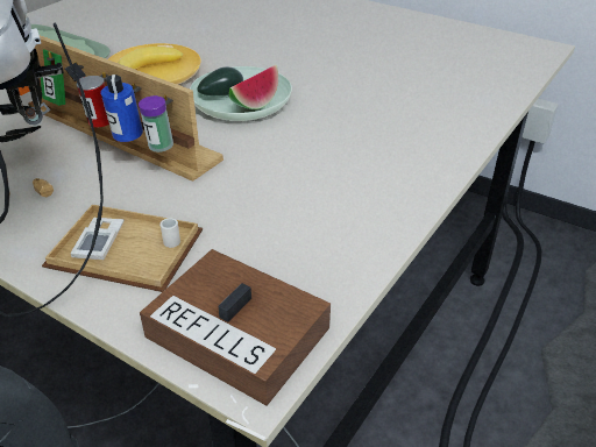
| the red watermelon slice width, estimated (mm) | 60 |
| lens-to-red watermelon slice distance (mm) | 1154 |
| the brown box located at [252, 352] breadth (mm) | 186 |
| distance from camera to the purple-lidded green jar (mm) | 919 |
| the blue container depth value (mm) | 982 |
